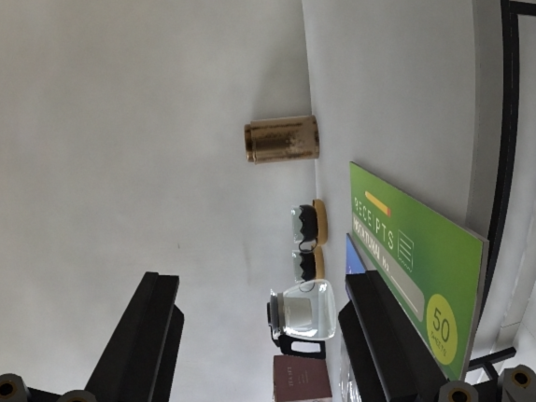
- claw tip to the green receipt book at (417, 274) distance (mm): 147
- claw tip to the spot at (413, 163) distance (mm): 158
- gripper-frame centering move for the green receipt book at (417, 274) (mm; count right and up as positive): [111, -58]
